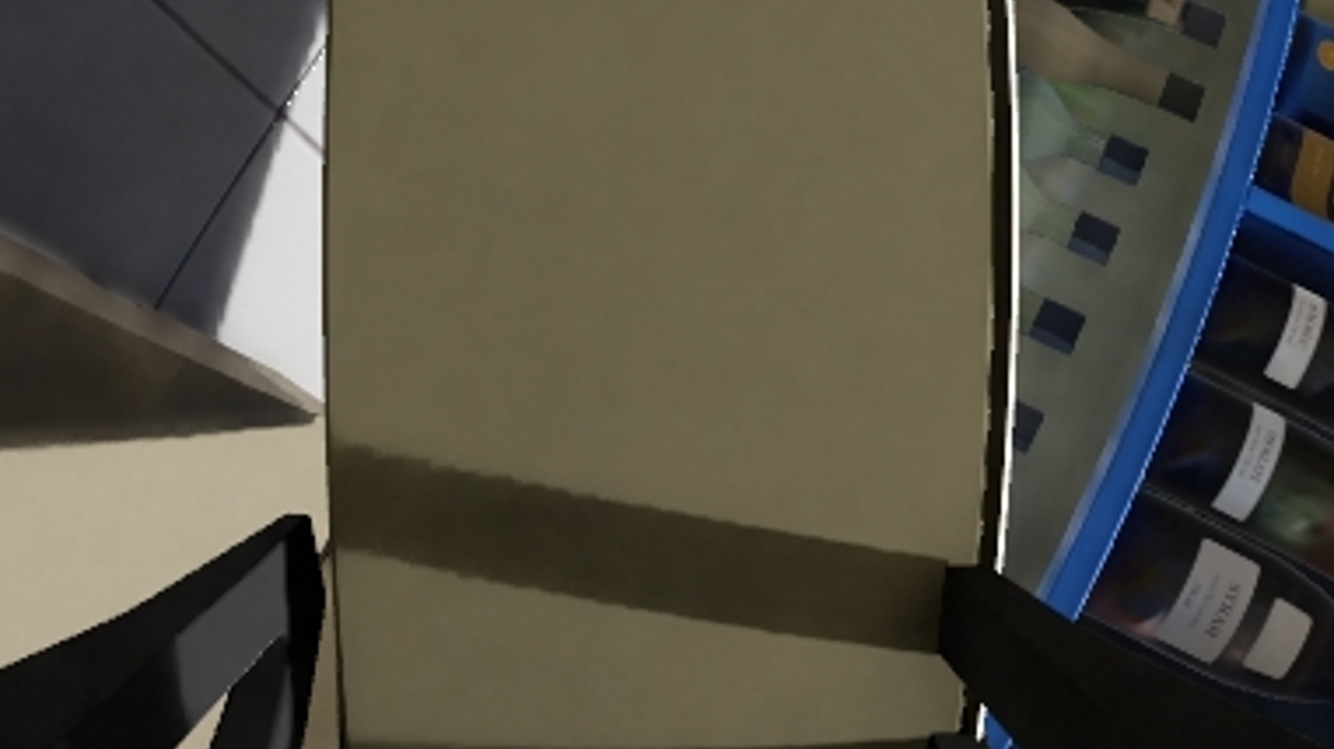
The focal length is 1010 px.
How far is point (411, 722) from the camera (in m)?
0.101
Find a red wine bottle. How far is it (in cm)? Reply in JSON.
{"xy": [1248, 589], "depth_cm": 49.2}
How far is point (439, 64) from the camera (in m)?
0.096
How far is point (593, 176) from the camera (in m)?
0.096
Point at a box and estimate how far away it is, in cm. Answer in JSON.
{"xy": [726, 460], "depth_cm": 9.7}
